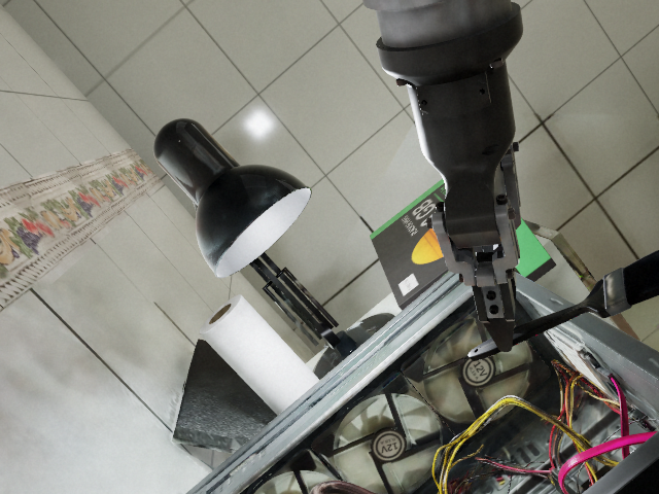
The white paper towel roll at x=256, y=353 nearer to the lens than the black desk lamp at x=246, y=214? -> No.
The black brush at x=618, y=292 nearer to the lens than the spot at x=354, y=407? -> Yes.
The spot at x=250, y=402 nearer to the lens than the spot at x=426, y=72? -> No.
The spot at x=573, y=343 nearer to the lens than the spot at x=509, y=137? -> No.
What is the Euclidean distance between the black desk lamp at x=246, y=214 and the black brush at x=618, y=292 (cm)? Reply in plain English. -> That's roughly 31.0 cm.
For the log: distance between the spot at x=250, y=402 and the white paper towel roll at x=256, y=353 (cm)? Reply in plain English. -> About 13.6 cm.
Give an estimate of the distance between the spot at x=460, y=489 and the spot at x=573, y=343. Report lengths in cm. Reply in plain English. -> It's about 20.8 cm.
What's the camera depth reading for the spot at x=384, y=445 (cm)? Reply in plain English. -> About 67.7 cm.
